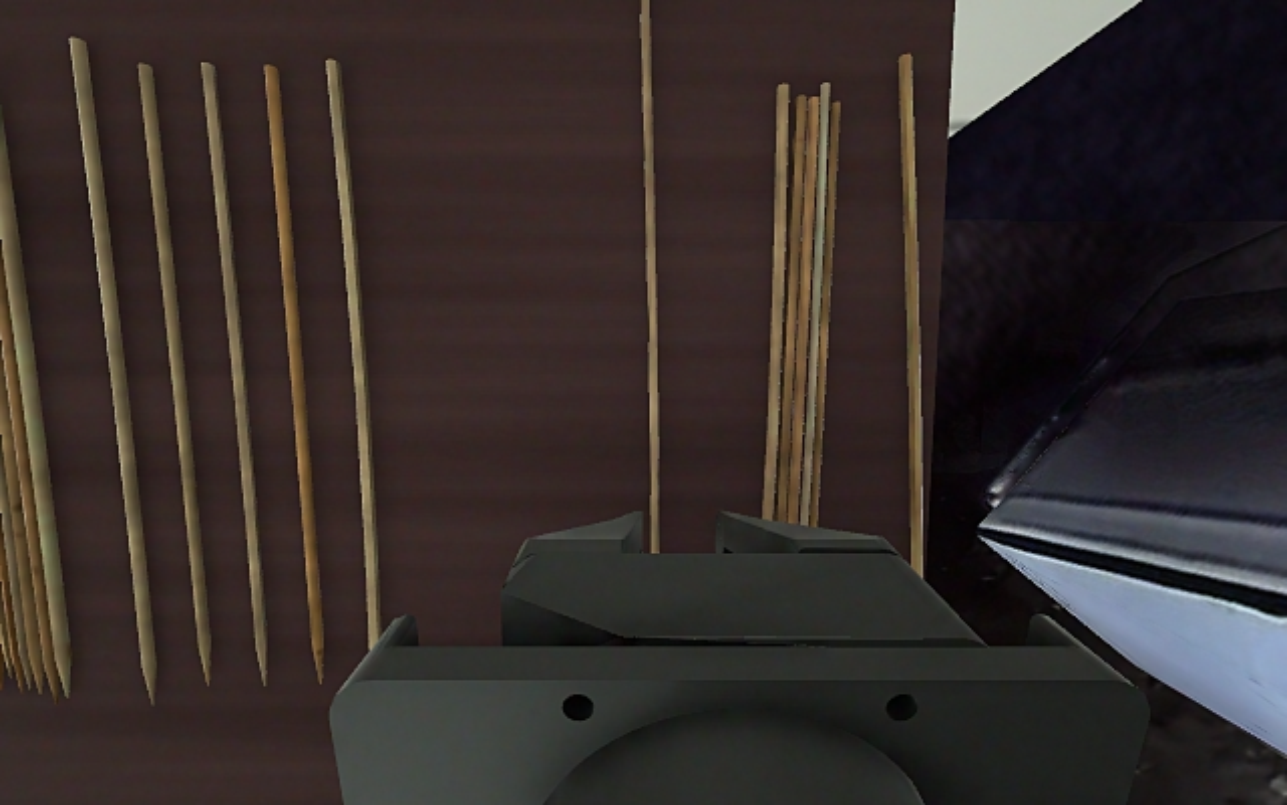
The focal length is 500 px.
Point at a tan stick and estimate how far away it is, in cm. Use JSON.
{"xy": [909, 206], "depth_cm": 17.1}
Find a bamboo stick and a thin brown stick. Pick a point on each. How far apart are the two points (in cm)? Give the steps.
Bamboo stick: at (97, 170), depth ≈ 16.9 cm
Thin brown stick: at (821, 353), depth ≈ 17.7 cm
Offset in the image plane ≈ 25.6 cm
Depth offset = 17.7 - 16.9 = 0.8 cm
Distance = sqrt(offset in the image plane^2 + depth offset^2) = sqrt(25.6^2 + 0.8^2) = 25.6 cm
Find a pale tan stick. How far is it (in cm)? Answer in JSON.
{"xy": [648, 135], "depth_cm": 16.9}
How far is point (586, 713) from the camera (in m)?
0.06
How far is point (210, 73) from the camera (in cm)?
16.6
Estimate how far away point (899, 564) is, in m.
0.08
